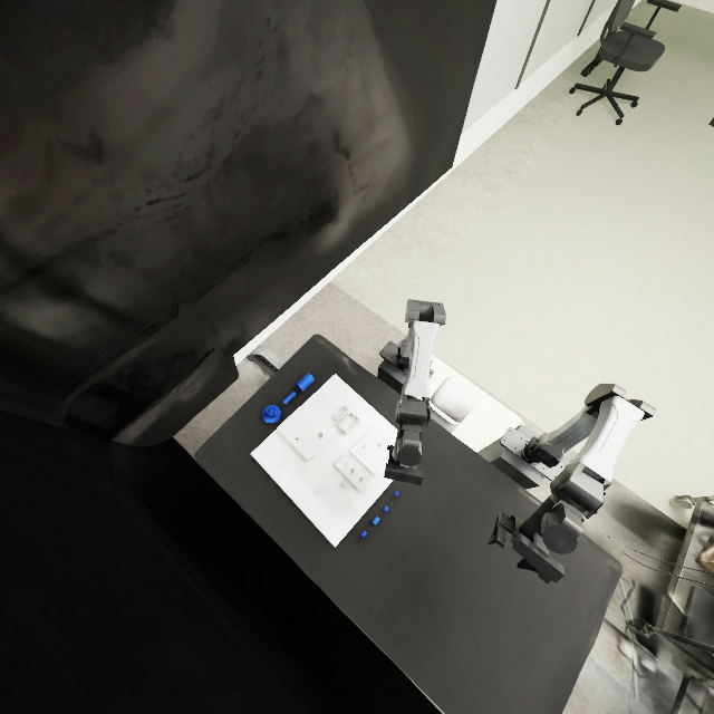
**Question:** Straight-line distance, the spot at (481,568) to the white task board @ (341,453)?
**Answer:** 513 mm.

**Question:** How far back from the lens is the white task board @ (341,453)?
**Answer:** 1155 mm.

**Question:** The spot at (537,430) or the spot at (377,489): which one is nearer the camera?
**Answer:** The spot at (377,489).

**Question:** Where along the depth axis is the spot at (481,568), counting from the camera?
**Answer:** 1024 mm.

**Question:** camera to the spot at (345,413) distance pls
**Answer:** 1201 mm.

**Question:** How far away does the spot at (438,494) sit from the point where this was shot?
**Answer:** 1109 mm.

